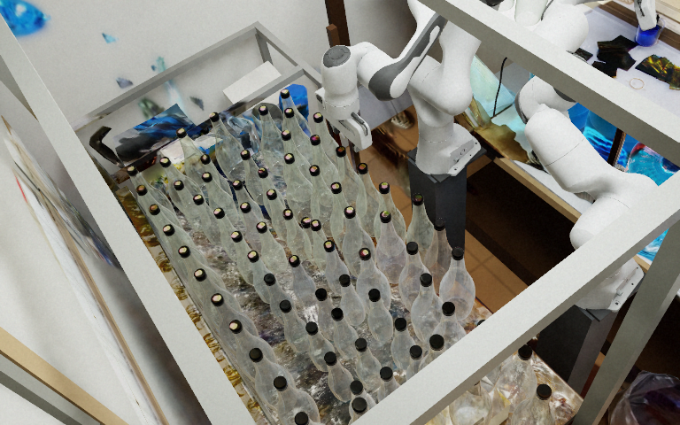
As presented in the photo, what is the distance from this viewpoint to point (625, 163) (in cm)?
212.2

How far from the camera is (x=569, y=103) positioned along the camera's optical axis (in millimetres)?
1382

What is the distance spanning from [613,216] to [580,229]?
0.076m

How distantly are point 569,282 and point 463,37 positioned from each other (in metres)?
1.148

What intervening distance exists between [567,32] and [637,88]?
37.5cm

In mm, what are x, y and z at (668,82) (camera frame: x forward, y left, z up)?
(1655, -891, 352)

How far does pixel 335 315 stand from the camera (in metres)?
1.499

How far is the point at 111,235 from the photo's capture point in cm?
80.6

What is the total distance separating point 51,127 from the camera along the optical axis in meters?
0.956

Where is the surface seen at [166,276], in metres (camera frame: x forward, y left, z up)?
(1.607, 0.459, -0.169)

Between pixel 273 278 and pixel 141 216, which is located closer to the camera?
pixel 273 278

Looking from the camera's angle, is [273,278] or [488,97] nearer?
[273,278]

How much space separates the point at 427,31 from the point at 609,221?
2.008 feet

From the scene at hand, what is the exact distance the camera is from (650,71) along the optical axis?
5.530 ft

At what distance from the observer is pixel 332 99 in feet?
5.039

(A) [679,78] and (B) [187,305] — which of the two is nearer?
(B) [187,305]

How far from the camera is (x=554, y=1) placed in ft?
5.146

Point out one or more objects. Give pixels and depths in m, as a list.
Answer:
- bottle (268, 253): 1.778 m
